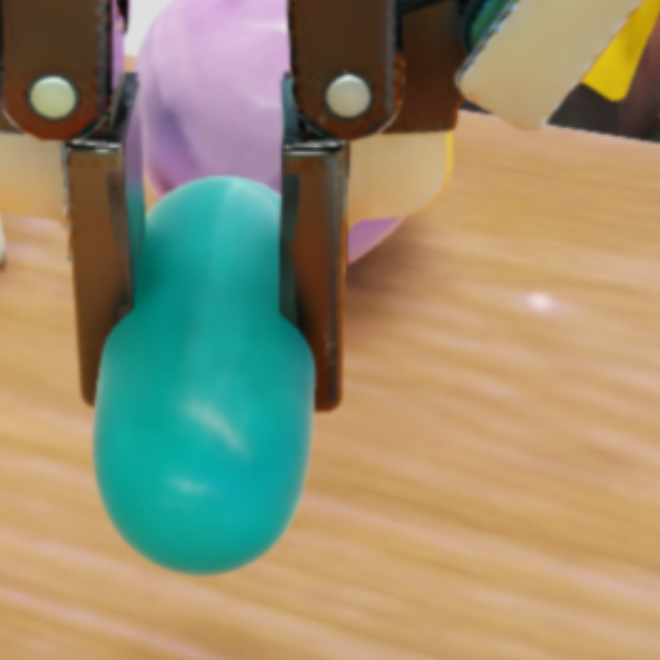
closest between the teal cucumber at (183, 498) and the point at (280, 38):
The teal cucumber at (183, 498)
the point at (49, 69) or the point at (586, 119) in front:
The point at (49, 69)
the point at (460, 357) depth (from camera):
31.2 centimetres
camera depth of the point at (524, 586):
26.0 centimetres
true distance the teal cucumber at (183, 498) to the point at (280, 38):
14.6 centimetres
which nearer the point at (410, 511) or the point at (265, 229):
The point at (265, 229)
